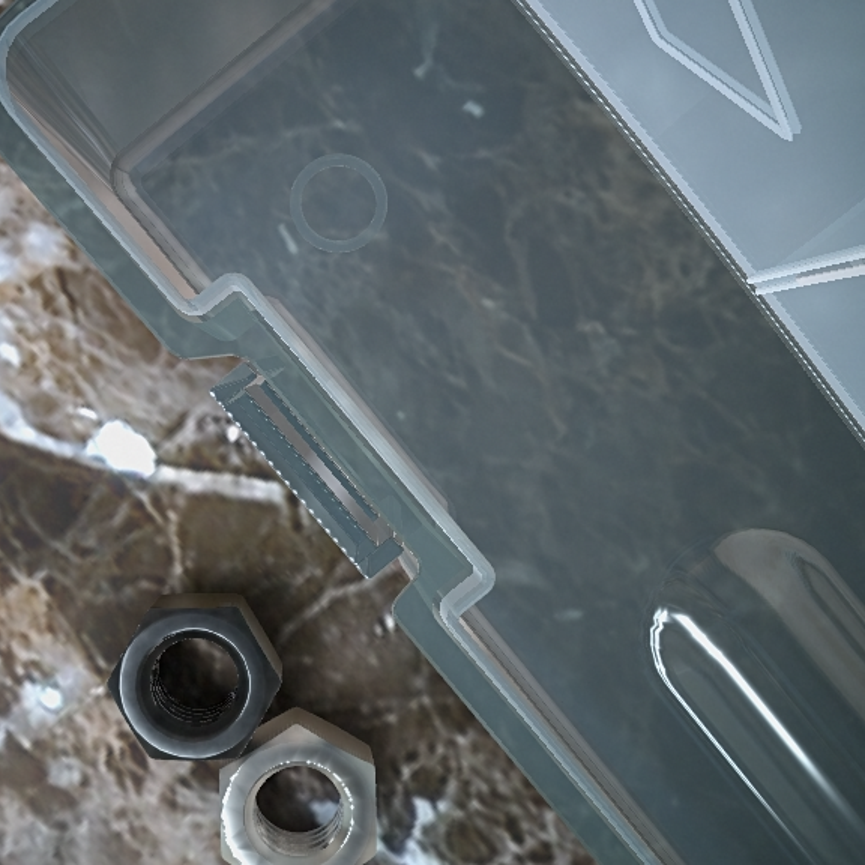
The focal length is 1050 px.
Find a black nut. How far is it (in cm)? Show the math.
Location: (235, 619)
Opposite edges: (151, 758), (243, 597)
Apparent size = sqrt((243 - 151)^2 + (758 - 597)^2) = 185 px
True size: about 2.5 cm
Distance from the camera = focal length * true size / apparent size = 1050 * 2.5 / 185 = 14.2 cm
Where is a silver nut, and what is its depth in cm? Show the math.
Location: (263, 847)
Opposite edges: (219, 786), (375, 786)
Apparent size = 375 - 219 = 156 px
True size: about 2.1 cm
Distance from the camera = focal length * true size / apparent size = 1050 * 2.1 / 156 = 14.1 cm
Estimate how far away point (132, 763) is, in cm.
15.2
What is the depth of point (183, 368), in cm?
15.1
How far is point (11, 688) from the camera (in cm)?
15.2
